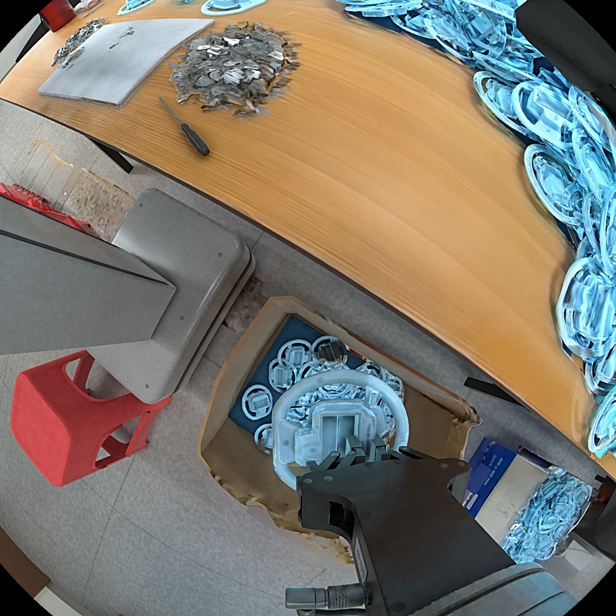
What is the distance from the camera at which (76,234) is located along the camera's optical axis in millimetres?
392

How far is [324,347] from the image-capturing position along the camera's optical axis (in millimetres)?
768

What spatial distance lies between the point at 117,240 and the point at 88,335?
0.403m

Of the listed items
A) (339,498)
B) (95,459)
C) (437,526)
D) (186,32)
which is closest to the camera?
(437,526)

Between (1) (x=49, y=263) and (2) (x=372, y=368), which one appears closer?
(1) (x=49, y=263)

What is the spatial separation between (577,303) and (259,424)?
0.806 m

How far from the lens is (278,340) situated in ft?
2.642

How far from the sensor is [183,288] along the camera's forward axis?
64.3 centimetres

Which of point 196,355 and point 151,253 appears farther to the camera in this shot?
point 196,355

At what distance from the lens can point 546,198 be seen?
0.196m

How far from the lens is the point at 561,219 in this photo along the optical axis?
0.192 m

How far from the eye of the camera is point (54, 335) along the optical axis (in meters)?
0.284

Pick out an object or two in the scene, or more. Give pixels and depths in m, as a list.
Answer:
- pale blue wheel-shaped component [305, 442]: 0.167 m
- round blue component [529, 518]: 0.512 m
- pale blue housing [261, 400]: 0.765 m
- small screwdriver [187, 129]: 0.199 m

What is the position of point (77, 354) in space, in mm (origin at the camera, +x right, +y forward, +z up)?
(-738, 658, -150)

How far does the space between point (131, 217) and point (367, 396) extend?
787 mm

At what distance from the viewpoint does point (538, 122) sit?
176 mm

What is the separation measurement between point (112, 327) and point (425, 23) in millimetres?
707

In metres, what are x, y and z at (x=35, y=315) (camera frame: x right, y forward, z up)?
(-0.356, 0.235, -0.010)
